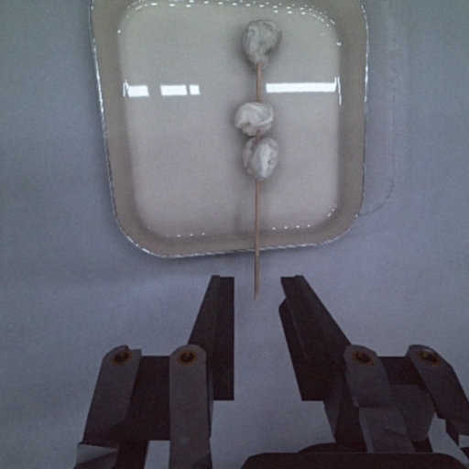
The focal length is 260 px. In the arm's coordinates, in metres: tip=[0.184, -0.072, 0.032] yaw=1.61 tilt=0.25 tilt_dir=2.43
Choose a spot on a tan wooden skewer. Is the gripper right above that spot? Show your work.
Tan wooden skewer: at (256, 293)
Where the gripper would land: (242, 272)
Offset right in the picture ≈ 0.004 m
Offset up in the picture ≈ -0.006 m
Picture right, in the arm's axes = (cos(yaw), sin(yaw)) = (cos(1.61), sin(1.61)) = (-0.039, 0.999)
Picture up, in the arm's axes = (-sin(yaw), cos(yaw)) = (-0.999, -0.039)
Move = offset right × picture right + offset up × picture up = 0.004 × (-0.039, 0.999) + (-0.006) × (-0.999, -0.039) = (0.006, 0.004) m
Goal = tip + move = (0.184, -0.072) + (0.006, 0.004) = (0.190, -0.068) m
Distance to move = √(0.006² + 0.004²) = 0.007 m
Lined up (within 0.02 m)? 0.007 < 0.02, so yes
